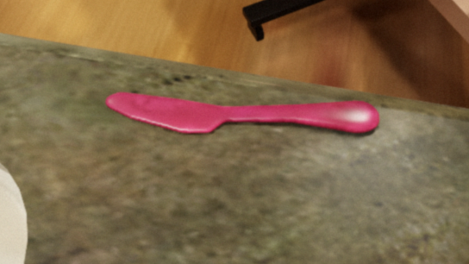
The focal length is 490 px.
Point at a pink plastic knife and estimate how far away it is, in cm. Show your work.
Pixel: (143, 108)
Opposite edges: (114, 111), (379, 120)
Apparent size = √((379 − 114)² + (120 − 111)²) = 265 px
True size ≈ 16.3 cm
Depth = focal length × true size ÷ apparent size = 490 × 16.3 ÷ 265 = 30.1 cm
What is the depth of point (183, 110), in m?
0.305
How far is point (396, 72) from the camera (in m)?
1.440
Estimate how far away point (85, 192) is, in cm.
27.8
